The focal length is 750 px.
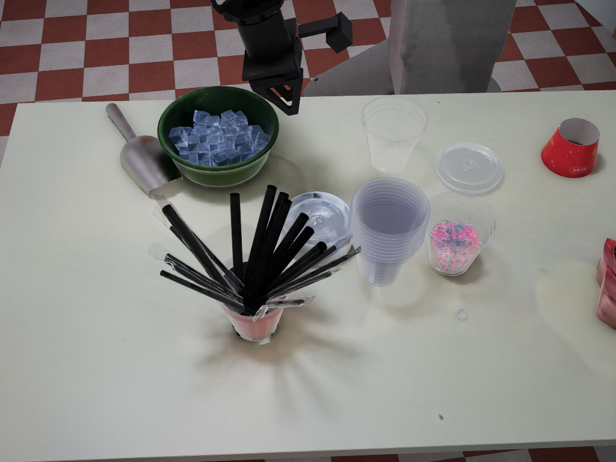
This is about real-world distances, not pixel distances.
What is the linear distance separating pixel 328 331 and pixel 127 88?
1.620m

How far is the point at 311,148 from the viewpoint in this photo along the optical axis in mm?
1152

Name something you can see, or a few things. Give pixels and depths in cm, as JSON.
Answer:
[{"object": "clear plastic lid", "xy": [471, 163], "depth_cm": 112.0}, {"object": "wrapped straw", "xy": [190, 277], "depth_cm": 82.7}, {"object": "clear plastic cup", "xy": [399, 144], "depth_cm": 104.9}, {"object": "red paper sleeve", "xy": [579, 164], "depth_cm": 110.6}]

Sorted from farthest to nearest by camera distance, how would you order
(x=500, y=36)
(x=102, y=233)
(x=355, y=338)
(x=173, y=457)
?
1. (x=500, y=36)
2. (x=102, y=233)
3. (x=355, y=338)
4. (x=173, y=457)

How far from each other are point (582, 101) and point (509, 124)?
5.60 inches

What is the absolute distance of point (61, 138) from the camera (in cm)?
115.6

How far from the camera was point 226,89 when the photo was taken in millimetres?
1135

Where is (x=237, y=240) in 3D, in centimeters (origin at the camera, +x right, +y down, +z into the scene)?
(-8.4, 1.2, 88.9)

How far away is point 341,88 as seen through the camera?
1750 millimetres

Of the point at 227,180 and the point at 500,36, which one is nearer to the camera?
the point at 227,180

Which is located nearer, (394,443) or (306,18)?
(394,443)

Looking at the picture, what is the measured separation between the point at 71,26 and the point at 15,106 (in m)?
0.411

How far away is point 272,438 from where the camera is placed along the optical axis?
85.8cm

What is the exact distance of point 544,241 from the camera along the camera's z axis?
1.045 meters

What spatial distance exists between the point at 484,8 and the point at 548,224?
0.412m

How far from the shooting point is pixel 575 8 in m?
2.647

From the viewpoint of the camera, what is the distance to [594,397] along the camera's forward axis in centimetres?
89.7

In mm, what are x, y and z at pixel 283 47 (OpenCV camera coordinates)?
(-30, -224, 915)
